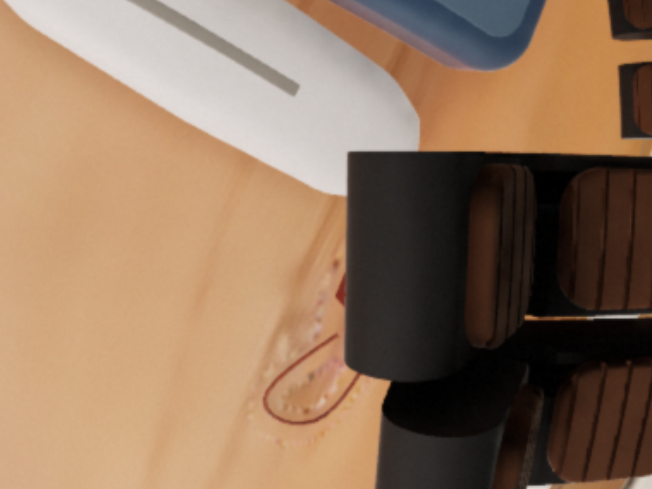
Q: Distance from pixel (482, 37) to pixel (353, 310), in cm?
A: Best guess: 9.8cm.
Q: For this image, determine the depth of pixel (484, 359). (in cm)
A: Somewhere near 6.3cm.
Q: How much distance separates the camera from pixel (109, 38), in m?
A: Around 0.102m.
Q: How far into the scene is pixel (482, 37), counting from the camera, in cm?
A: Approximately 12.0cm.
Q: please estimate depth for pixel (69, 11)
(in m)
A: Somewhere near 0.098m.
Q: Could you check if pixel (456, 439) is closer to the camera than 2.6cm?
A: No
